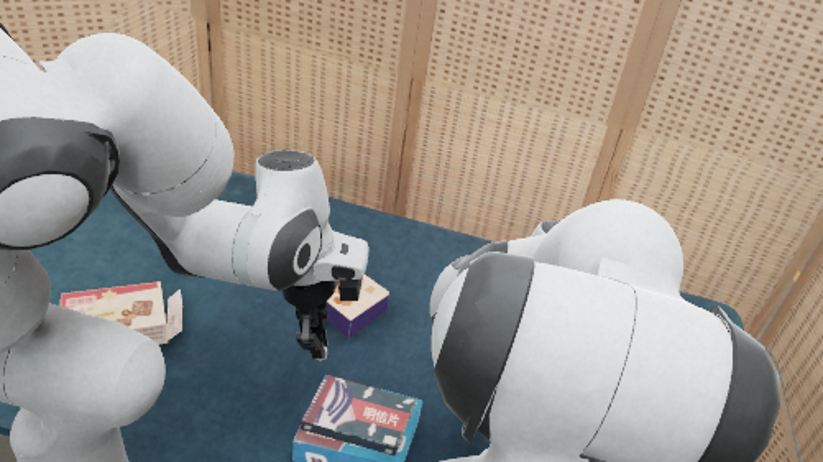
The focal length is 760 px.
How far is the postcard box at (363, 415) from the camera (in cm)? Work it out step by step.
True size ~ 14.5 cm
Edge pixels: (312, 401), (405, 427)
Size in pixels = sqrt((405 - 312)**2 + (427 - 401)**2) = 97 px
Depth = focal length * true size / size in pixels = 760 * 14.5 / 97 = 113.6 cm
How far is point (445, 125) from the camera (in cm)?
183.7
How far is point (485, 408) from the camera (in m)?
0.448
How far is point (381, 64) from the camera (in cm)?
177.6
